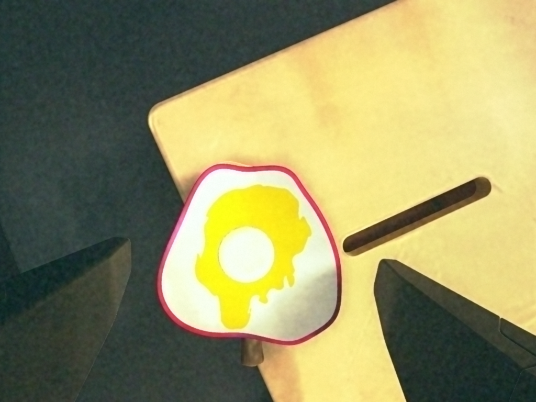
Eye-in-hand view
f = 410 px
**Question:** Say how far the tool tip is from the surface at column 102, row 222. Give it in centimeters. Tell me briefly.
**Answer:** That's about 17.3 cm.

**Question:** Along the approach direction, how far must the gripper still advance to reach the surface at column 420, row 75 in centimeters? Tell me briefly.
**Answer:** Around 5.6 cm forward.

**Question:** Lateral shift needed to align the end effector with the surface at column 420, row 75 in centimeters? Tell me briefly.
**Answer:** Best guess: 6.0 cm right.

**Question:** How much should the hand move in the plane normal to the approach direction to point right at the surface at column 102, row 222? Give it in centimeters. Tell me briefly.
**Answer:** Move 9.5 cm left and 4.7 cm down.

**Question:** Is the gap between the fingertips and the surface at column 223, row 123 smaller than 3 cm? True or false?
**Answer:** false

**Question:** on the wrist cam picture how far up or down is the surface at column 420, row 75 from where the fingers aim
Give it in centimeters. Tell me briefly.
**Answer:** Roughly 4.6 cm up.

